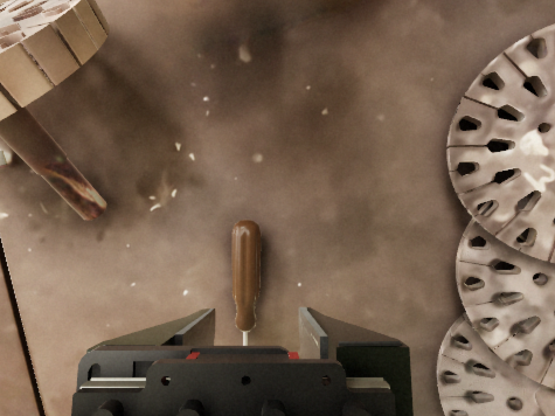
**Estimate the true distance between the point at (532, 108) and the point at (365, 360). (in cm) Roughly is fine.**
17 cm

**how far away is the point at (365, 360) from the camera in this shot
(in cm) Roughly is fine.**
11 cm

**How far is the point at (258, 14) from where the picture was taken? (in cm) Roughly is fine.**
20 cm

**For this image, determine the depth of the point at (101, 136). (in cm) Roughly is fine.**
21 cm

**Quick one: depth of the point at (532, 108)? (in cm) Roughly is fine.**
19 cm

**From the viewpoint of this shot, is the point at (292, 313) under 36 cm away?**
yes

